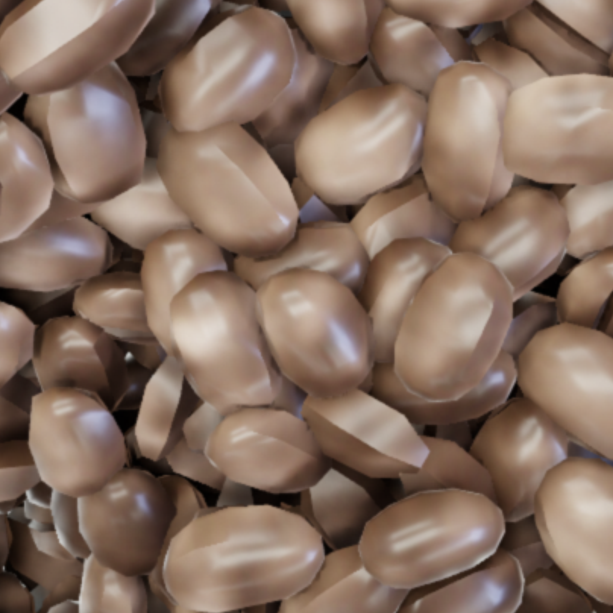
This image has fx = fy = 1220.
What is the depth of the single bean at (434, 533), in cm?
8.2
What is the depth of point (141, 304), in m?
0.087
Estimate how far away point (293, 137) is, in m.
0.090
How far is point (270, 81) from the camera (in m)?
0.083
